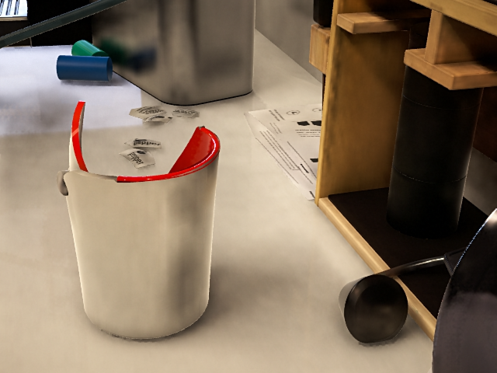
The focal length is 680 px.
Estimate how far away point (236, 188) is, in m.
0.571
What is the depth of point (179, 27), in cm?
70.3
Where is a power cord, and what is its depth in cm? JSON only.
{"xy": [88, 8], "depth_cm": 55.1}
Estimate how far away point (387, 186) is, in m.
0.555
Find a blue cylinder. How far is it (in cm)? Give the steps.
Position in the image: (98, 68)
Edge pixels: (56, 67), (112, 69)
Size in the image = sqrt((112 - 56)^2 + (69 - 67)^2) = 56 px
Physical size: about 6.5 cm
Distance = focal length * physical size / size in the image = 680 * 6.5 / 56 = 78.9 cm
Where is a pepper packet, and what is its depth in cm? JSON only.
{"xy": [142, 158], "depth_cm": 60.9}
